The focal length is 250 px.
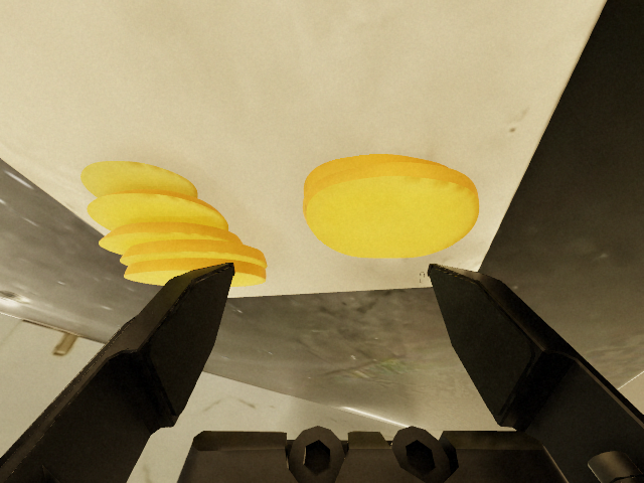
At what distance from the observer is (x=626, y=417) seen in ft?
0.140

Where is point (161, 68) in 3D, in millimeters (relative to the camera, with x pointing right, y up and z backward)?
(-49, 52, -76)

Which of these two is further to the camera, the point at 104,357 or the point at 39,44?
the point at 39,44

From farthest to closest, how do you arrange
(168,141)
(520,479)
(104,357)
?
(168,141), (104,357), (520,479)

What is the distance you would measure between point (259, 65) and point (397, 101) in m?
0.044

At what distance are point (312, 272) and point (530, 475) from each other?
0.464 ft

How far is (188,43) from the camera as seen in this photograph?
7.1 cm

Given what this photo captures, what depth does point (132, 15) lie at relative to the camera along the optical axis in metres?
0.067

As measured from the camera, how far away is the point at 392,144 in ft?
0.300

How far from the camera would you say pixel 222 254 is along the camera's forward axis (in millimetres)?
114

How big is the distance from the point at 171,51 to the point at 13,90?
0.060 m

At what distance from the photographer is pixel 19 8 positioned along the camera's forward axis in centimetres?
6.7

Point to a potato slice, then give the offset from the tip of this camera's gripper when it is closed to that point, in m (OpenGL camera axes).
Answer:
[105, 180], offset (-0.090, 0.035, 0.005)

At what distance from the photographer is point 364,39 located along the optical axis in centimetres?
6.8

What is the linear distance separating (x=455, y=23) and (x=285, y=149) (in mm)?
61

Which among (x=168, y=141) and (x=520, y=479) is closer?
(x=520, y=479)

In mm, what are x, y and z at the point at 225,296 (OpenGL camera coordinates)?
(-37, -21, -96)

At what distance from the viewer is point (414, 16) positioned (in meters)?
0.064
